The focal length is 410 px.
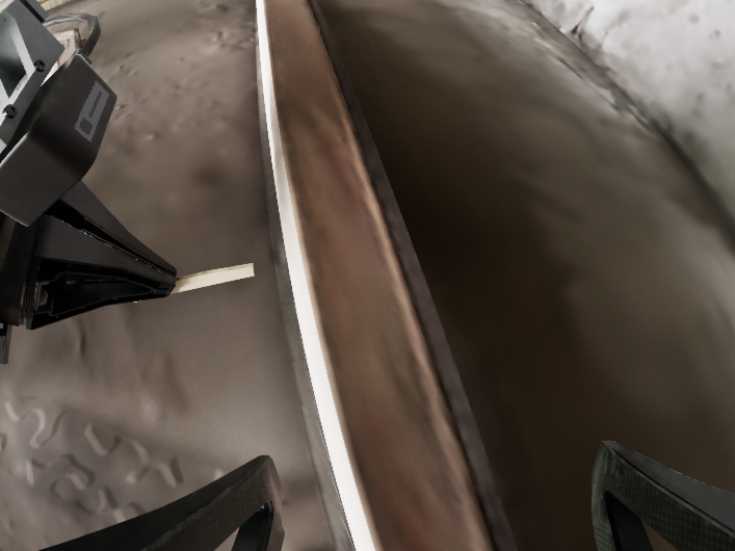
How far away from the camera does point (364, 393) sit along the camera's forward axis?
119 mm

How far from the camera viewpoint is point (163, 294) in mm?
197

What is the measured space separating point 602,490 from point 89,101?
0.568ft

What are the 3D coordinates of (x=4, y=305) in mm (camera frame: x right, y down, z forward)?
(-128, 8, 102)

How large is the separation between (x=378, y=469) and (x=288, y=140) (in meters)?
0.139

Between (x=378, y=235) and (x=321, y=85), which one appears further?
(x=321, y=85)

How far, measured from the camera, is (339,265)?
5.59 inches

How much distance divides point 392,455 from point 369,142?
13.6 cm

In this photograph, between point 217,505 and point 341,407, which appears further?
point 341,407

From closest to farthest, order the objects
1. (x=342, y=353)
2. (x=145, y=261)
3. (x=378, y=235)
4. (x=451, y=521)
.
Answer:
1. (x=451, y=521)
2. (x=342, y=353)
3. (x=378, y=235)
4. (x=145, y=261)

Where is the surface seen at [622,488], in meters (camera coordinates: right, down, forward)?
(0.053, 0.044, 0.065)

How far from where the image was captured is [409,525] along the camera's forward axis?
0.325 feet

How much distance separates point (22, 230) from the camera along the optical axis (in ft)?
0.378

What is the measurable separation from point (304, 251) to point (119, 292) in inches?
4.37

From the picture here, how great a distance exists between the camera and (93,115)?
9.5 centimetres

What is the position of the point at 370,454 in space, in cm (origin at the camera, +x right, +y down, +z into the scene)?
(0.0, 5.2, 10.9)

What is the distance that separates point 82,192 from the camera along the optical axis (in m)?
0.148

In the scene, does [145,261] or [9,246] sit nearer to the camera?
[9,246]

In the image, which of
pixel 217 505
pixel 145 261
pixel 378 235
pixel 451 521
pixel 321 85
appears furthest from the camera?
pixel 321 85

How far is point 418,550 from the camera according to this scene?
95mm

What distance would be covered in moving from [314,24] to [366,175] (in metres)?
0.158

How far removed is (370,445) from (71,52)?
52.4cm

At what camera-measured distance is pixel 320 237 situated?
0.147 metres
